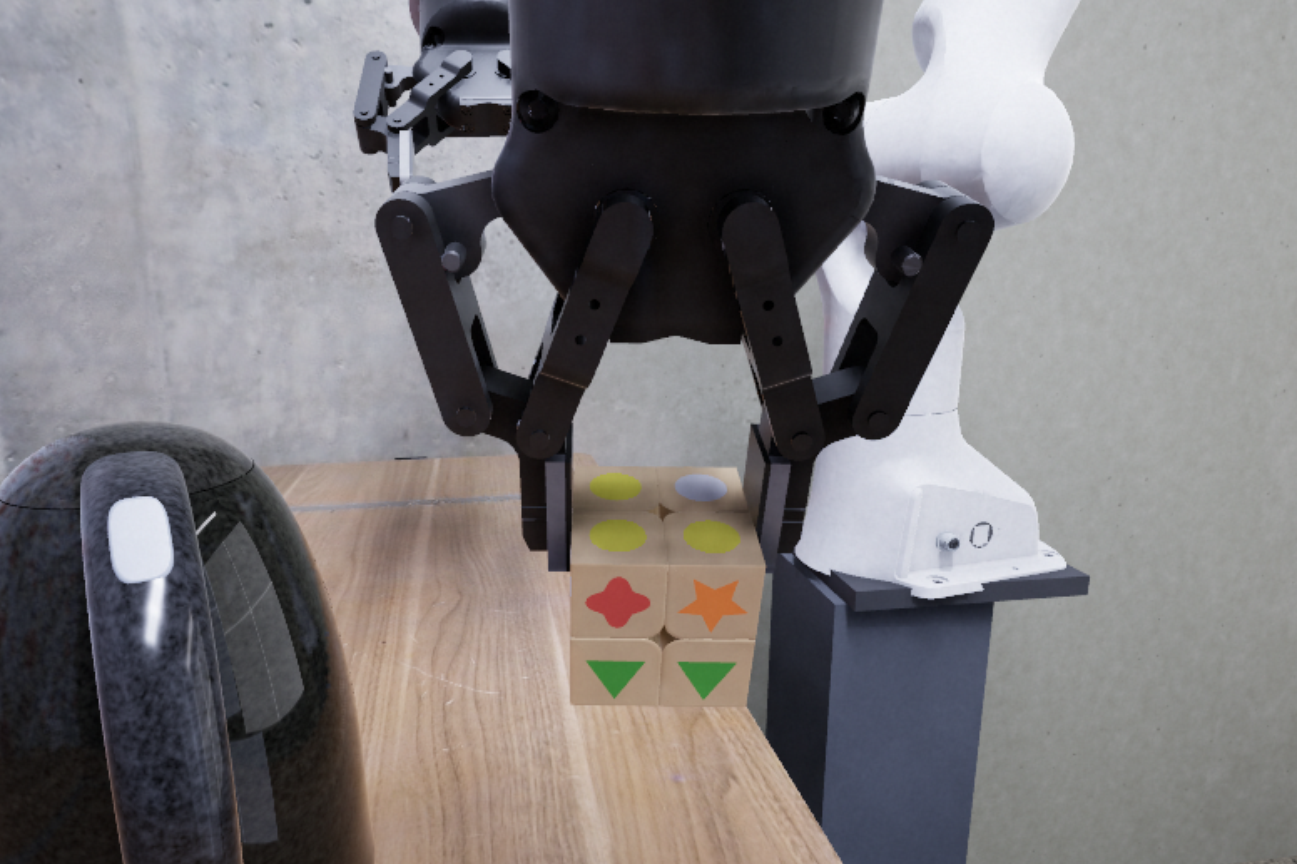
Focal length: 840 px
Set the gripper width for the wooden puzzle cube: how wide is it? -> Approx. 1.9 inches
